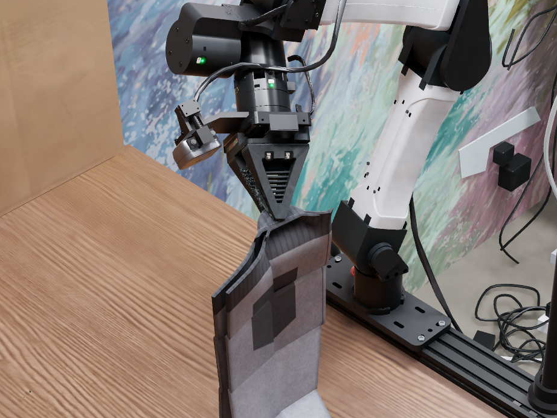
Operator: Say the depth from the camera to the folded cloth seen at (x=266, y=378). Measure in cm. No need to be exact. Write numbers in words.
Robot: One hundred forty-three centimetres
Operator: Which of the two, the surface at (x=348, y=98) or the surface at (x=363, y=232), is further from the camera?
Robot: The surface at (x=348, y=98)
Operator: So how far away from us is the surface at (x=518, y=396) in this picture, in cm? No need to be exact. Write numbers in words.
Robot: One hundred fifty-five centimetres
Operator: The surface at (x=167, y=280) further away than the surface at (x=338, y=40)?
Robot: No
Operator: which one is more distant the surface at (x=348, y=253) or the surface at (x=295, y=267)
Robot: The surface at (x=348, y=253)
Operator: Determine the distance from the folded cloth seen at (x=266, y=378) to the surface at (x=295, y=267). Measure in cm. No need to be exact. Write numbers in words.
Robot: Fourteen centimetres
